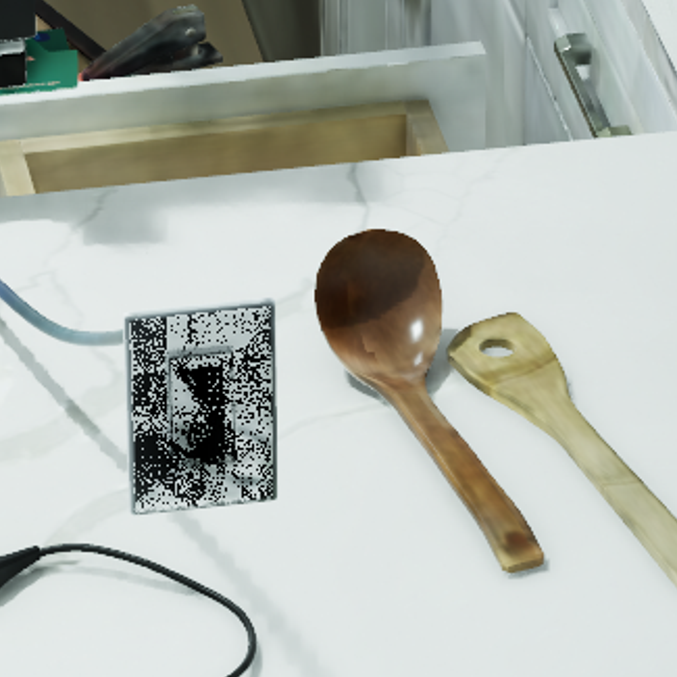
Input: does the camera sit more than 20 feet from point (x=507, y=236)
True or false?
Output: False
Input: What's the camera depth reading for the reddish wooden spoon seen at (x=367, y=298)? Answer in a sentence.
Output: Its depth is about 11.5 feet.
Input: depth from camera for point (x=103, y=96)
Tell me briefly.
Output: About 12.8 feet.
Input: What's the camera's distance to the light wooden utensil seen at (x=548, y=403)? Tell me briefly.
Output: About 11.3 feet.
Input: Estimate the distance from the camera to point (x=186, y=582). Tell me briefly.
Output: Roughly 10.8 feet from the viewpoint.
